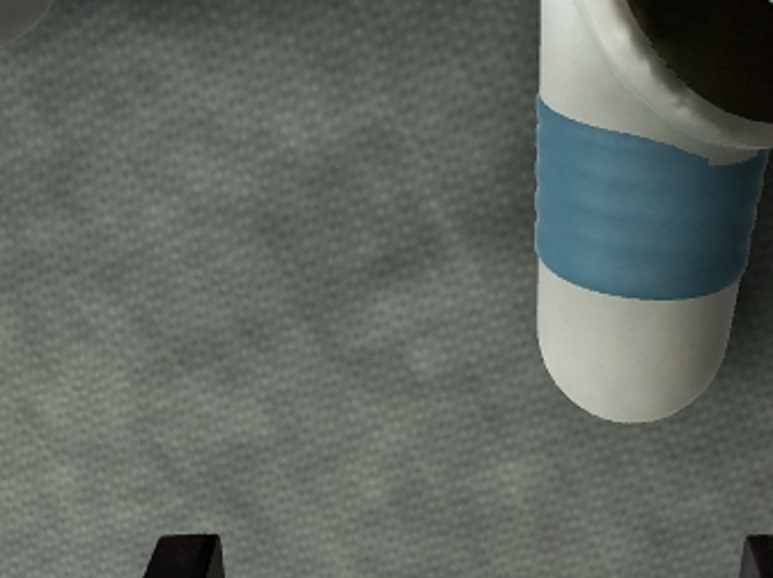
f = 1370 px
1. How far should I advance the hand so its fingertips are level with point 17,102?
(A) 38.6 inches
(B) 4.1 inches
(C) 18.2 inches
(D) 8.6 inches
(B) 4.1 inches
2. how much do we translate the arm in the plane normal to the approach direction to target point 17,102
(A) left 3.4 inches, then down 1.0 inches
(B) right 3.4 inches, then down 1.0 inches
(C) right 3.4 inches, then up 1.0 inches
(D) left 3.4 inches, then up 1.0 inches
(D) left 3.4 inches, then up 1.0 inches
